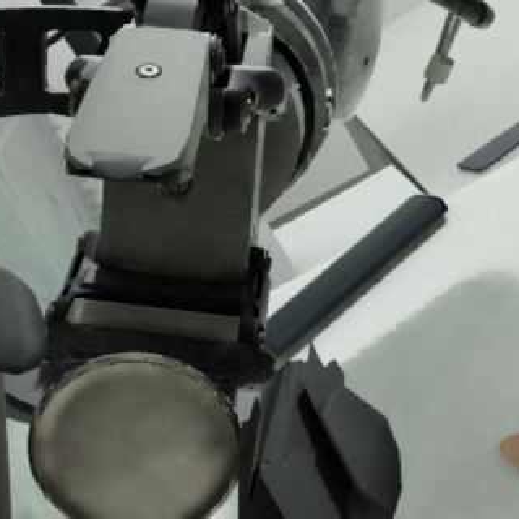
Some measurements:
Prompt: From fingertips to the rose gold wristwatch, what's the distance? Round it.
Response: 32cm

